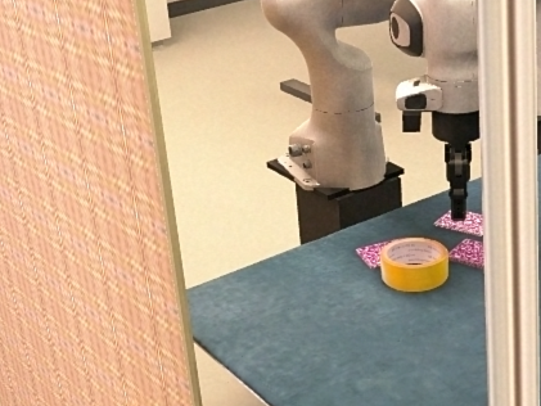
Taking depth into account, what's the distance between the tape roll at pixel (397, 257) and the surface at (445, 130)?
0.7 ft
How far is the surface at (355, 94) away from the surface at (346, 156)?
0.4 ft
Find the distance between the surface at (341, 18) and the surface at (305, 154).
0.9 ft
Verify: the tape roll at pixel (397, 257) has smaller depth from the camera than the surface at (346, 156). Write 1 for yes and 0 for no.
1
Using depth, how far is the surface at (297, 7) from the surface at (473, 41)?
1.3 ft
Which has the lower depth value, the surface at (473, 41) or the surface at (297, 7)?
The surface at (473, 41)
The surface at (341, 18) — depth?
5.9 ft
